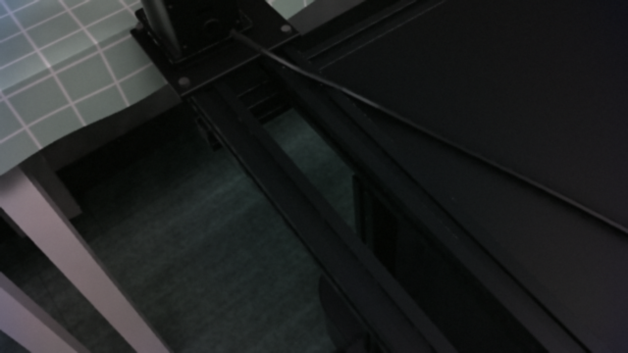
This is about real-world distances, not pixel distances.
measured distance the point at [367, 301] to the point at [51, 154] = 113.7 cm
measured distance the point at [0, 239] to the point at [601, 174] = 130.0 cm
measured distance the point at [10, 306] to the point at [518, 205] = 63.2 cm
